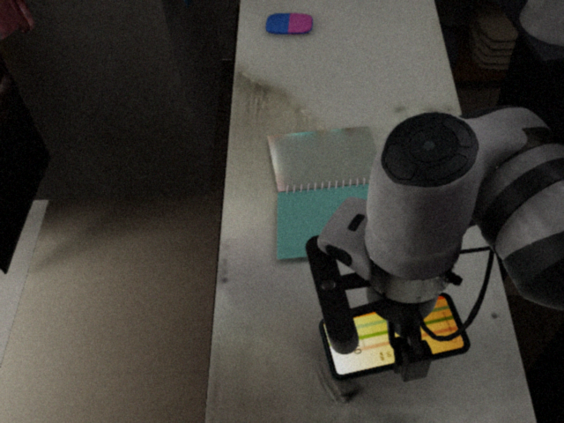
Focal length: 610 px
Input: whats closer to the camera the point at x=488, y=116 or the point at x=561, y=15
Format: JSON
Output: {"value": "point at x=488, y=116"}
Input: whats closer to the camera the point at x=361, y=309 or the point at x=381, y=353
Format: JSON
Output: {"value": "point at x=361, y=309"}
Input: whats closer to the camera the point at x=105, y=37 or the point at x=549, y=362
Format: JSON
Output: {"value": "point at x=549, y=362"}
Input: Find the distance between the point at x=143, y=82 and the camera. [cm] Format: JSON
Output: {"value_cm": 210.5}
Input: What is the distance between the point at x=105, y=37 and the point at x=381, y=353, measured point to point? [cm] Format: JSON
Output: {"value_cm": 158.3}
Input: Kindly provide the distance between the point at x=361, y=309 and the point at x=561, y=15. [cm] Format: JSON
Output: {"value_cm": 81.2}
